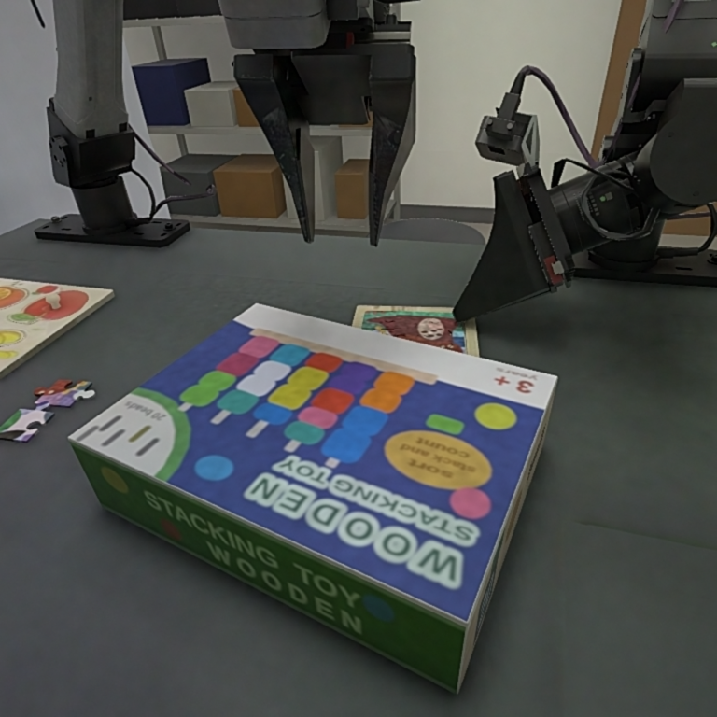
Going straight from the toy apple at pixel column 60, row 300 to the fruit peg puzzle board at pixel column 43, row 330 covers 61 mm.
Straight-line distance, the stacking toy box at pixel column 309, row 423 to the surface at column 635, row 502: 193 mm.
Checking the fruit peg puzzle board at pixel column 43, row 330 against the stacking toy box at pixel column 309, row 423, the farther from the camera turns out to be the fruit peg puzzle board.
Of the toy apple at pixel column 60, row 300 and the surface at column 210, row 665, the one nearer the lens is the surface at column 210, row 665.
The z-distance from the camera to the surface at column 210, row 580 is 268 mm.
